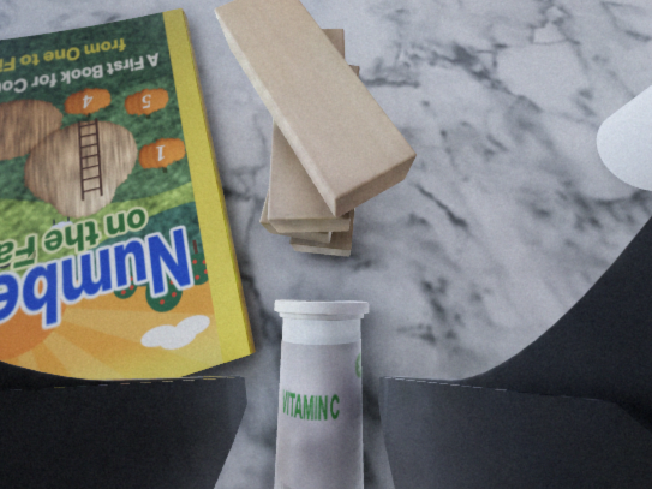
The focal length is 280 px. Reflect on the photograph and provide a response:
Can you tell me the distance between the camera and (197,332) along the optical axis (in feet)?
0.380

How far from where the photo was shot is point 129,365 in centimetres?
11.4

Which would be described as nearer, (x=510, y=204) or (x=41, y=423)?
(x=41, y=423)

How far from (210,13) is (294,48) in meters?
0.131

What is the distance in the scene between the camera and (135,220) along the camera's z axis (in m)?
0.127

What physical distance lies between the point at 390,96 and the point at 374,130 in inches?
3.54

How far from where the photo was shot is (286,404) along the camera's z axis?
9.1 cm

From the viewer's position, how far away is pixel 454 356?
11.5 centimetres

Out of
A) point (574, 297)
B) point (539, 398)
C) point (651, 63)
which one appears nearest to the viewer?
point (539, 398)

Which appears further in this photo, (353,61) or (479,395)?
(353,61)

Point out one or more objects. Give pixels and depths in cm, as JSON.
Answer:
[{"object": "wooden block", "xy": [322, 97], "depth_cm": 7.5}, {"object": "small white tube", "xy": [332, 483], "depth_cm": 8.3}]

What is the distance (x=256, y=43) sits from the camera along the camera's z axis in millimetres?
80

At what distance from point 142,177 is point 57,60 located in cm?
8.8

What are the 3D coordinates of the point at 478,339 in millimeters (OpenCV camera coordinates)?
(64, 39, 116)

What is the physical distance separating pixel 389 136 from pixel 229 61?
0.132m

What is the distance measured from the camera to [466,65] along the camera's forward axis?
14.5cm

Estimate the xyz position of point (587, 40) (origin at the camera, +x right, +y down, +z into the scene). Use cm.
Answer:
(15.1, -11.8, 14.5)

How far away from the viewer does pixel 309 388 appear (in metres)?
0.087
